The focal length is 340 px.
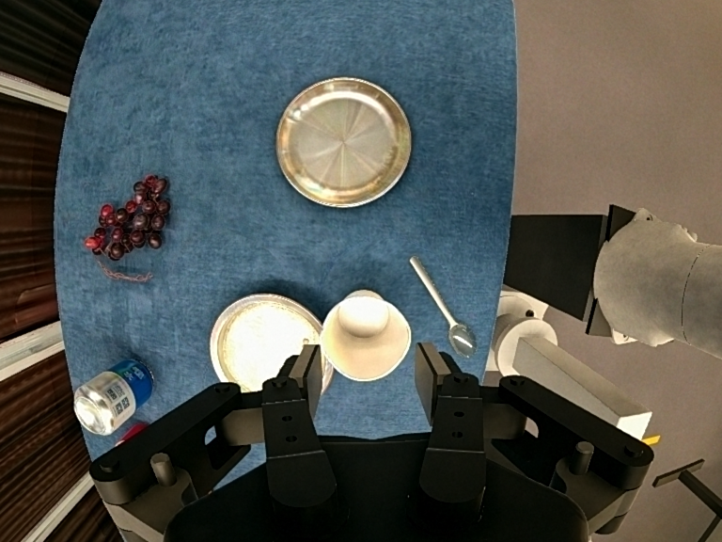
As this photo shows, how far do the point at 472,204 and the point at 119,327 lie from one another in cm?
46.5

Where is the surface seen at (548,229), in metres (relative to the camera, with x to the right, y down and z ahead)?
(0.303, -0.068, 0.497)

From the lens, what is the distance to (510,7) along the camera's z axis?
0.317 metres

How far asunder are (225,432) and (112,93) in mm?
467

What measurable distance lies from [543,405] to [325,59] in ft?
1.243

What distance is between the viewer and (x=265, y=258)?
36.3 centimetres

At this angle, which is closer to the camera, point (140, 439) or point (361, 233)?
point (140, 439)

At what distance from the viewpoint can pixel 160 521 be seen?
0.051 meters

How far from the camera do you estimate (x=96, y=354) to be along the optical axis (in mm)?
381

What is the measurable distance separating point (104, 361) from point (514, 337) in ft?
2.686

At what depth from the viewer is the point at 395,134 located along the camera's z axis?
0.342 metres

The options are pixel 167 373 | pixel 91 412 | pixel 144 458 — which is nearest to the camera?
pixel 144 458

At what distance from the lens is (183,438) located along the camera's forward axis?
0.074 metres

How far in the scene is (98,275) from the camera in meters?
0.365

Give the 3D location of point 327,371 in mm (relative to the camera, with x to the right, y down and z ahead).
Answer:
(-34, 102, 341)

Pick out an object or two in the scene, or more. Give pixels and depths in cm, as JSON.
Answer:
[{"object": "white cup", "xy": [366, 324], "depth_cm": 36.8}, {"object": "metal bowl", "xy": [222, 371], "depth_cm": 34.3}, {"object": "silver metal plate", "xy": [355, 147], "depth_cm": 34.6}, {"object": "metal spoon", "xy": [466, 346], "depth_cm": 37.6}, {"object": "dark red grapes", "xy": [143, 223], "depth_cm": 32.5}]

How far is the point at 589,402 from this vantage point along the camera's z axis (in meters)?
0.449

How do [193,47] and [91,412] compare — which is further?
[193,47]
